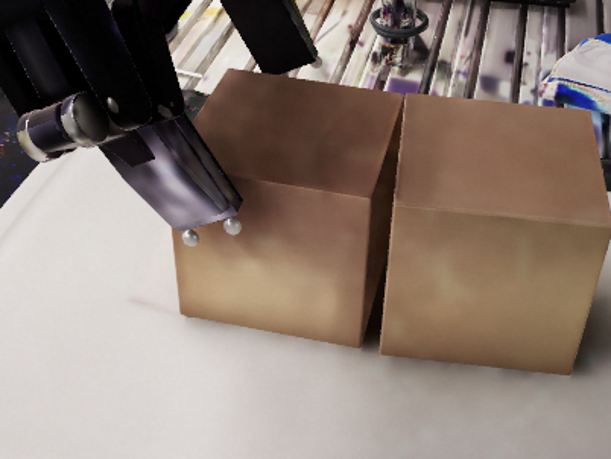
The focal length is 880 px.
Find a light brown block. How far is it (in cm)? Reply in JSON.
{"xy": [543, 222], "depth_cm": 23.4}
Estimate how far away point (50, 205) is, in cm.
32.1
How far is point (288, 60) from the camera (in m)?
0.297
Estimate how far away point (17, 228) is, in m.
0.310
